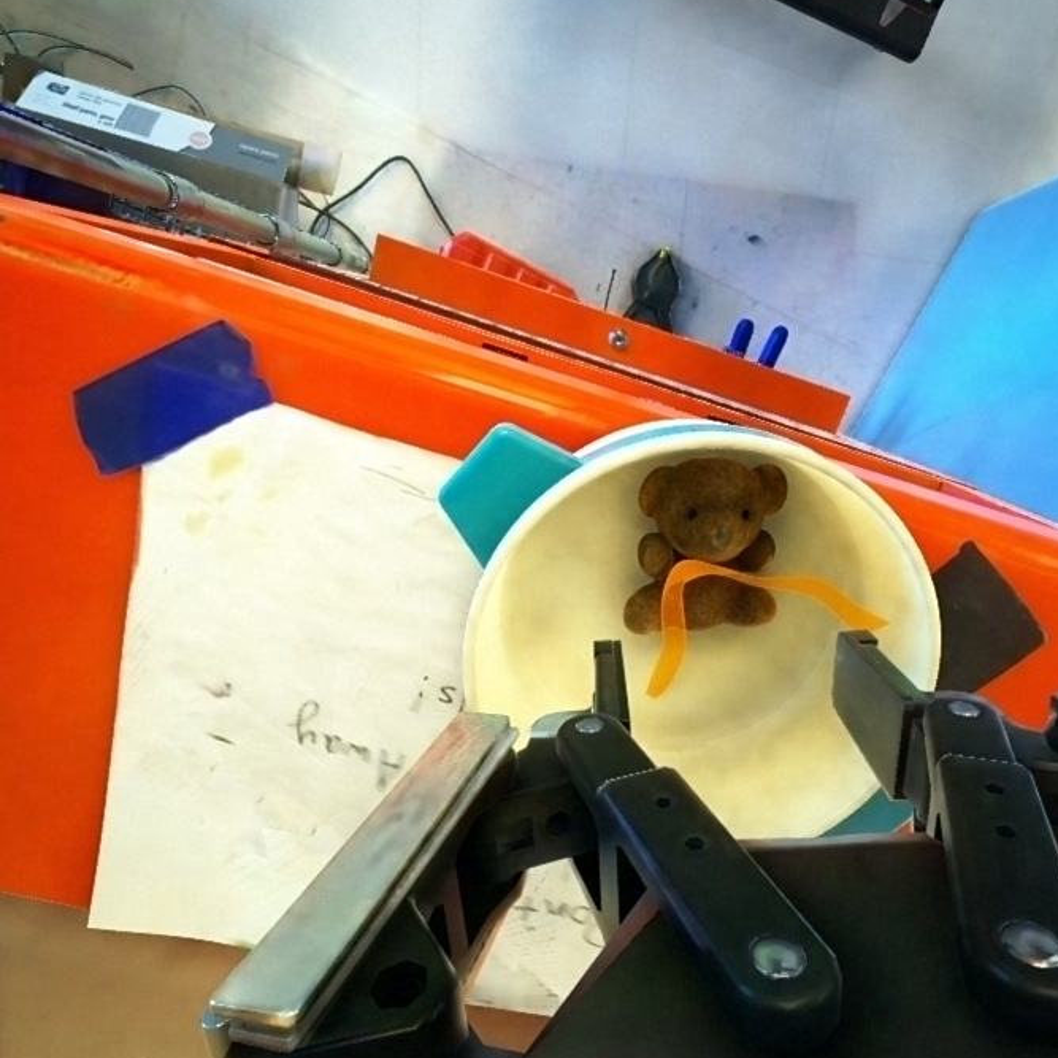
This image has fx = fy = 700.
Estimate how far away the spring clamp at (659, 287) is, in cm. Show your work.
True size ≈ 7.4 cm
Edges: (633, 280), (678, 293)
Size in pixels = √((678 - 633)² + (293 - 280)²) = 47 px
Depth = focal length × true size / size in pixels = 700 × 7.4 / 47 = 110.2 cm
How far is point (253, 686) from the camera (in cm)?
24.5
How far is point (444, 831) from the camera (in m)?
0.094
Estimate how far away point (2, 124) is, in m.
0.400
